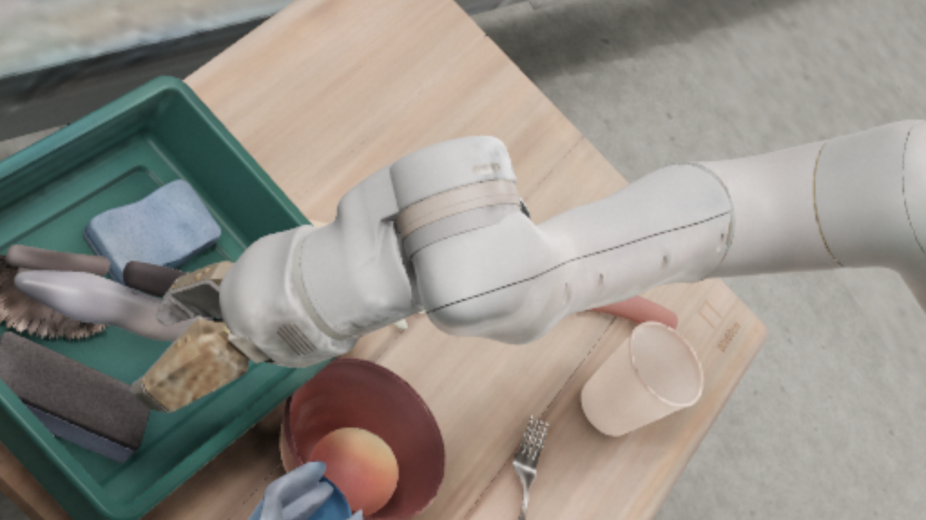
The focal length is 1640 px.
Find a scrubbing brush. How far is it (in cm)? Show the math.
Pixel: (33, 294)
Edge pixels: (73, 338), (85, 254)
Apparent span = sqrt((85 - 73)^2 + (338 - 254)^2) = 85 px
Physical span: about 6.6 cm
Distance = focal length * physical span / apparent span = 1640 * 6.6 / 85 = 127.3 cm
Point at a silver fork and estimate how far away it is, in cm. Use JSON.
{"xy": [528, 475], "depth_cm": 149.3}
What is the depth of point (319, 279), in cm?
106.0
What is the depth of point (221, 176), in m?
1.402
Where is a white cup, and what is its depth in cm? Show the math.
Pixel: (649, 361)
Edge pixels: (599, 431), (688, 342)
Apparent span = sqrt((688 - 599)^2 + (431 - 342)^2) = 126 px
Physical span: about 12.0 cm
Distance = focal length * physical span / apparent span = 1640 * 12.0 / 126 = 156.2 cm
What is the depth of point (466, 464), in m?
1.463
